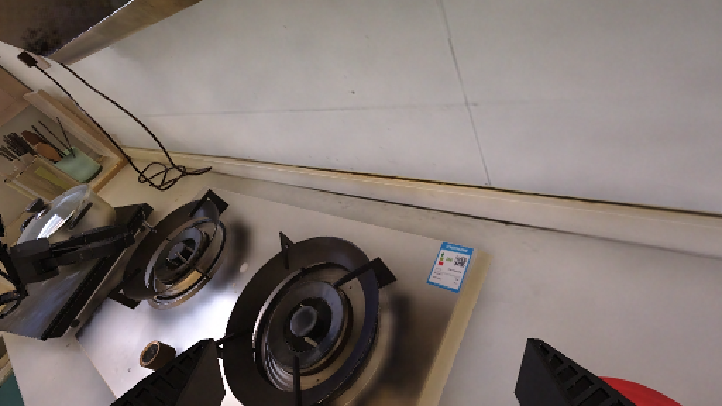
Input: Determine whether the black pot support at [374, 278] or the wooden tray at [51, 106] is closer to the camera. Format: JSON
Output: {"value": "black pot support"}
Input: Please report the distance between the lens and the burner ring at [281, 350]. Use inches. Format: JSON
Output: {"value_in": 18.4}
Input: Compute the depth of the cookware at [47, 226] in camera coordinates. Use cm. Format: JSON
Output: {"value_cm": 79.0}
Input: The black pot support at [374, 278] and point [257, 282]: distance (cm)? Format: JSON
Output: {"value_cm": 20.8}
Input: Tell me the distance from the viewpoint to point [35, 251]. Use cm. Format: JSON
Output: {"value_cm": 61.9}
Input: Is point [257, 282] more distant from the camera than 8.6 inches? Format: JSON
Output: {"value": true}
